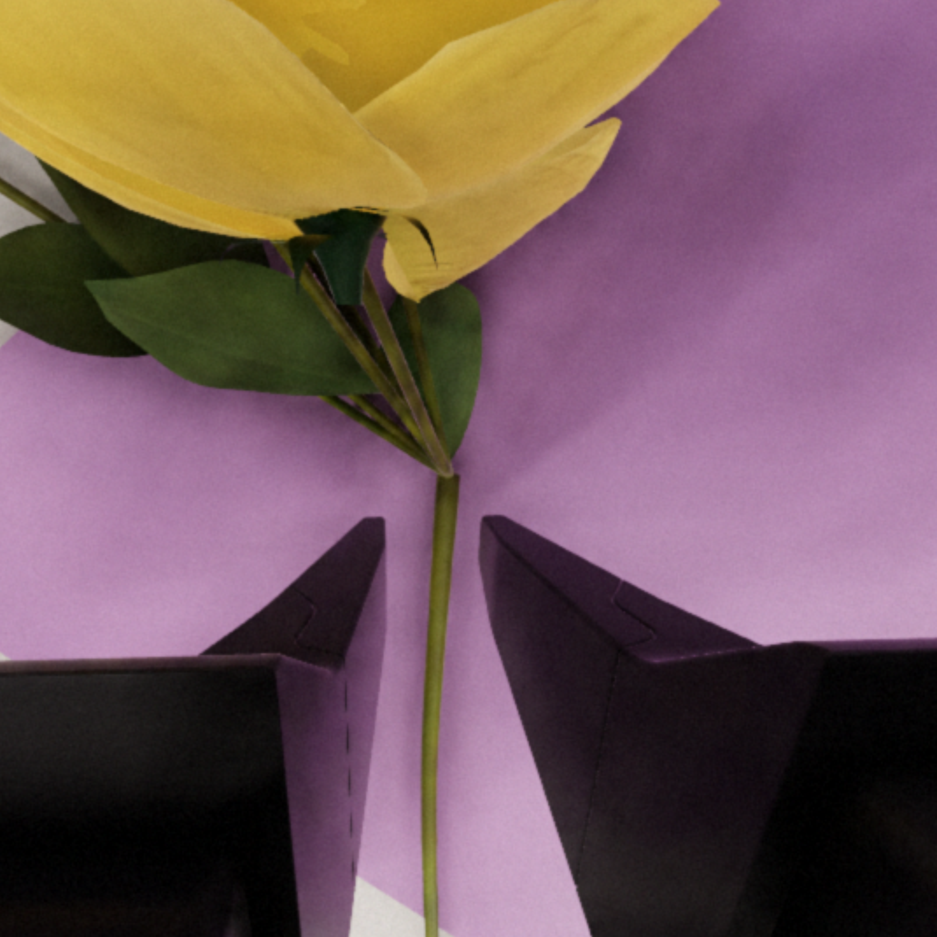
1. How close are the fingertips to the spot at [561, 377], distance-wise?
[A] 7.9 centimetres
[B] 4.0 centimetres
B
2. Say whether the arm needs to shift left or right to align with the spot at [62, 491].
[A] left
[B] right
A
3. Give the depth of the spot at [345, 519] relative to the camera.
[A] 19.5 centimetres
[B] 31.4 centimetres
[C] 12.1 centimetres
C
